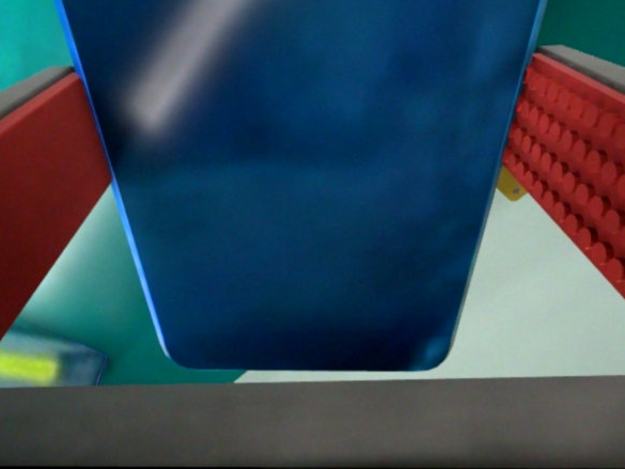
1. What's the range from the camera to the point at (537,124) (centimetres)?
8.5 centimetres
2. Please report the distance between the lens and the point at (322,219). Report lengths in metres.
0.104 metres
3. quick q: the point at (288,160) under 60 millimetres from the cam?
no
